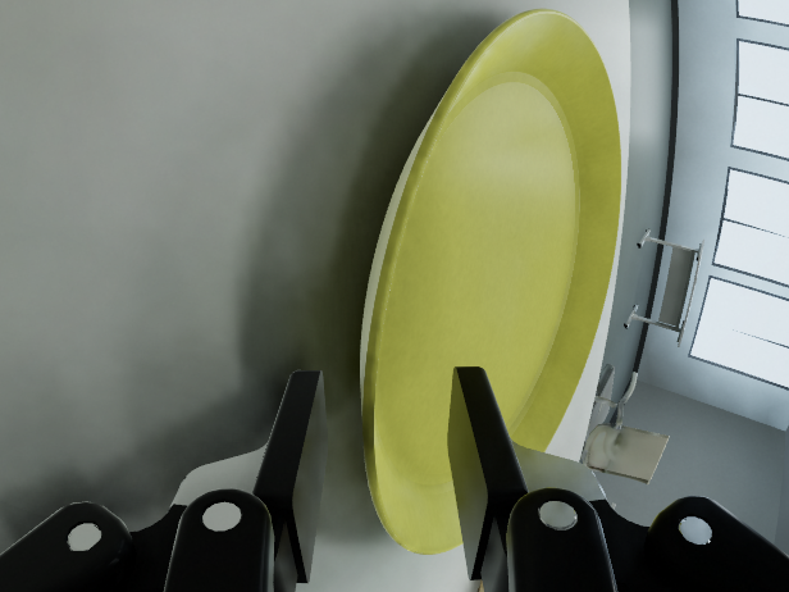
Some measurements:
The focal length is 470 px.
### left or right of the gripper, the yellow-green plate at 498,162? Use a full sentence.
To center on the yellow-green plate, the arm must translate right.

### From the jaws, how far left or right is the surface at 497,204? A rough figure will do. Use a full sentence.
Centering the tool tip on the surface at 497,204 calls for a sideways translation of 0.03 m to the right.

### Determine the axial distance between the fingertips and the yellow-green plate. A rough figure will do. Use a full sentence.
The remaining forward travel before the fingers are even with the yellow-green plate is 0.06 m.

### How far is the surface at 497,204 from me, looking through this camera? A rough figure will do. Use a full sentence.
The photo places the surface at 497,204 at a depth of 0.14 m.

### How far must the fingertips go to be at the surface at 361,540? A rough figure will do. Use a full sentence.
The gap from the gripper tips to the surface at 361,540 is around 0.07 m.

### What's the forward offset of the surface at 356,28 from the fingertips along the tool axis? A rough figure will do. Use a full sentence.
Along the tool axis, the surface at 356,28 sits beyond the tool tip by 0.02 m.

